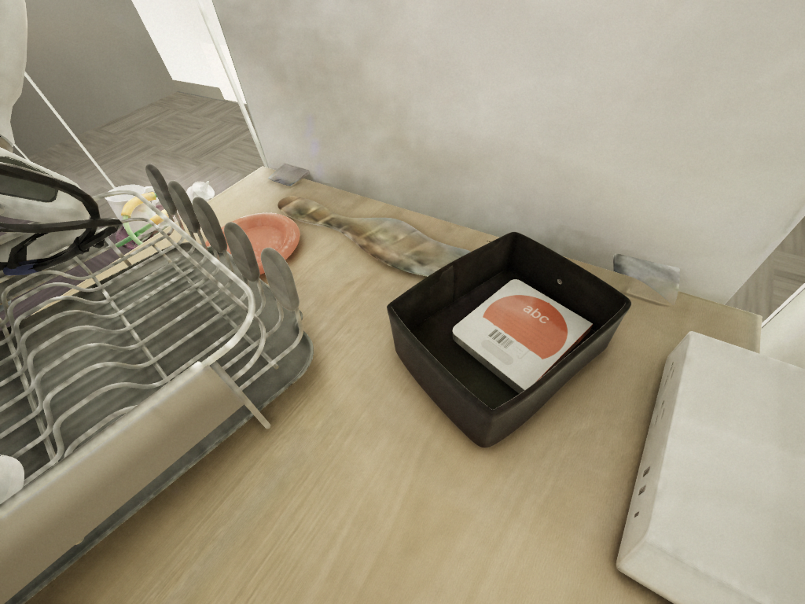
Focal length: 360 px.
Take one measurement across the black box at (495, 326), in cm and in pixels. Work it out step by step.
Real span ≈ 18.3 cm
Edges: (425, 392), (569, 259)
Apparent span = √((569 − 425)² + (392 − 259)²) = 196 px
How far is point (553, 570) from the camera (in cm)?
24.3
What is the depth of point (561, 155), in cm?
39.0
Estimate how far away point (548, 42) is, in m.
0.334
